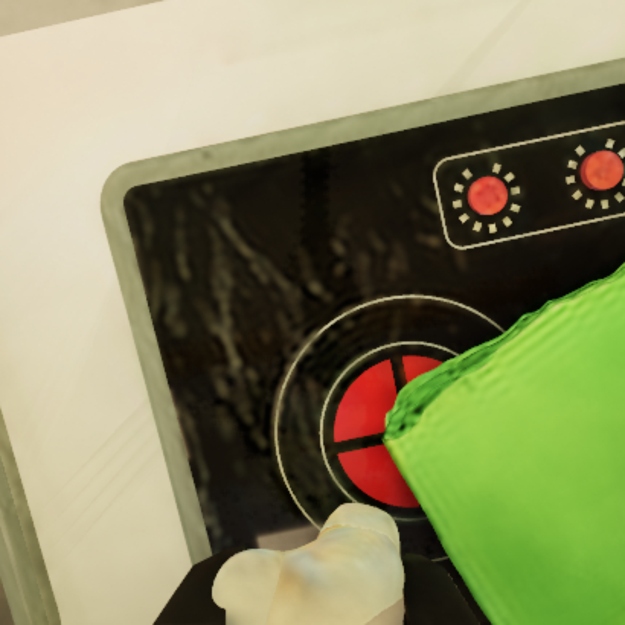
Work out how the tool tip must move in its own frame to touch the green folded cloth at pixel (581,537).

8.5cm to the right, then 1.3cm down, then 4.2cm forward

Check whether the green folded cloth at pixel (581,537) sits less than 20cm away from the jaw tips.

yes

